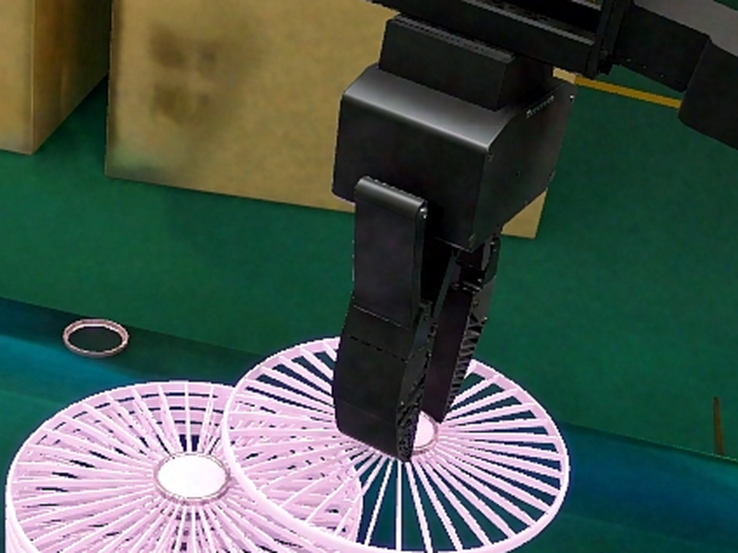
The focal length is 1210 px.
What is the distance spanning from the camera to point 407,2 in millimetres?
395

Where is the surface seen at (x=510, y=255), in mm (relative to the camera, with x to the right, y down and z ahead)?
(282, -42, 2407)

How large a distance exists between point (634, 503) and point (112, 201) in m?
1.88

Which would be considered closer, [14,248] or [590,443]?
[590,443]

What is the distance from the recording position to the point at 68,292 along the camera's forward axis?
205.0cm

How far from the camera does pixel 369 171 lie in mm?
402

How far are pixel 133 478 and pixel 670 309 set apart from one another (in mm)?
1942

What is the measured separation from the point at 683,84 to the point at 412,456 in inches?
7.42

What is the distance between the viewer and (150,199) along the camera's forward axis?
7.782ft

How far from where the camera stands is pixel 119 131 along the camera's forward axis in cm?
236.5

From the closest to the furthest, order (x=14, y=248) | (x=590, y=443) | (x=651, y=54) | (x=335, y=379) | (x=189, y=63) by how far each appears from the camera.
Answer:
1. (x=651, y=54)
2. (x=335, y=379)
3. (x=590, y=443)
4. (x=14, y=248)
5. (x=189, y=63)

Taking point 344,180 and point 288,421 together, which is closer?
point 344,180

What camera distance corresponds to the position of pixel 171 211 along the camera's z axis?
2.34 metres

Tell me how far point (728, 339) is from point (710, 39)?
2.00 metres

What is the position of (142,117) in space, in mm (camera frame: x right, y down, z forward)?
(-427, -300, 2350)

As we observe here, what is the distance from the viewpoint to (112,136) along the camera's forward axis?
2371mm

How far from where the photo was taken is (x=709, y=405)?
2.04 meters
